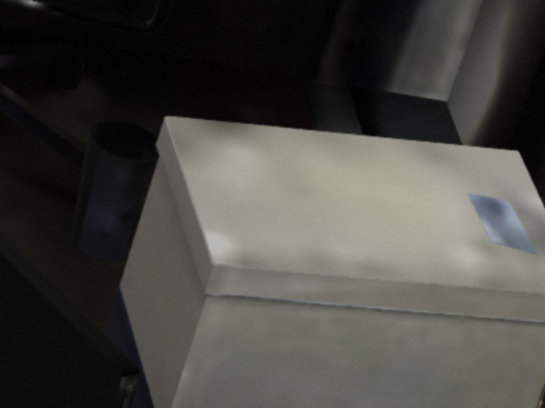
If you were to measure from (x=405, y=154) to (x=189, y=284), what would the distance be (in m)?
0.386

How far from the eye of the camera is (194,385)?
178.17 inches

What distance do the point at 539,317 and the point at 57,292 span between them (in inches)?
37.02

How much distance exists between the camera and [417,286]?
14.846ft

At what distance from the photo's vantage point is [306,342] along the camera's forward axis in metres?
4.535

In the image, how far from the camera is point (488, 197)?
186.50 inches

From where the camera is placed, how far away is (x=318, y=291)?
4.489 m

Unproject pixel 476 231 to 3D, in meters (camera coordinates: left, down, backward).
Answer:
(-0.240, 0.033, -4.659)

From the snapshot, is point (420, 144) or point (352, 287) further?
point (420, 144)

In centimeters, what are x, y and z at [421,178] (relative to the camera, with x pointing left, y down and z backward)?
(-17.9, -3.0, -473.1)

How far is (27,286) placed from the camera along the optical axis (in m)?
3.827

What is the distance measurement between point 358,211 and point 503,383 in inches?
10.55

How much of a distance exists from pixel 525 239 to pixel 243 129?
0.360 meters

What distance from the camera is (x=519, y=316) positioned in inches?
180.83

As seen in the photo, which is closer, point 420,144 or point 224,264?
point 224,264

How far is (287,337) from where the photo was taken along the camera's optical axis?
452.3 centimetres
